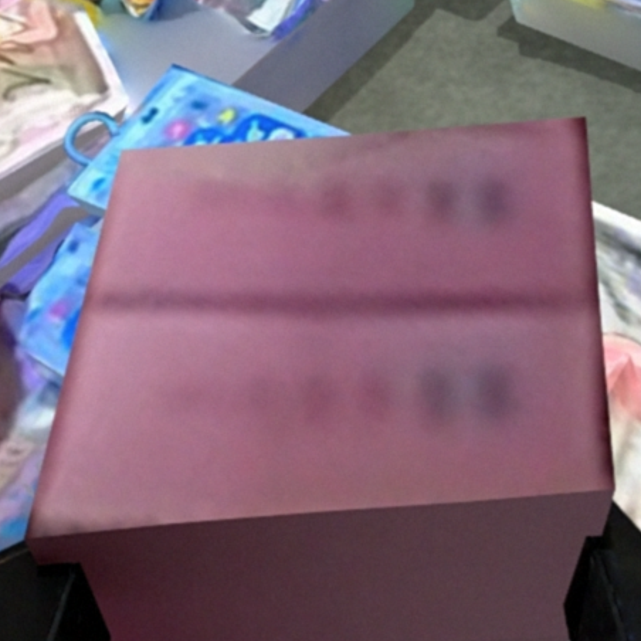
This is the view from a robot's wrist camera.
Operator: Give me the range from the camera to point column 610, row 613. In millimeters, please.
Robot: 107 mm
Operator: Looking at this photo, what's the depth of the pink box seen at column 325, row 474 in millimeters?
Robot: 113 mm
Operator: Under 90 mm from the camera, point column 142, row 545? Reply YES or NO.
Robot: NO
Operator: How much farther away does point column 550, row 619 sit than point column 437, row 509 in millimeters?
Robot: 23 mm
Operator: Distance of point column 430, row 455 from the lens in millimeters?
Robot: 113 mm
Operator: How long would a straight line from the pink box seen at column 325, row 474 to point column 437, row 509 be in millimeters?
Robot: 13 mm
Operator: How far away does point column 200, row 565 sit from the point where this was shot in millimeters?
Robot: 118 mm
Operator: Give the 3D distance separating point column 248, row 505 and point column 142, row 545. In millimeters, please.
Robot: 13 mm
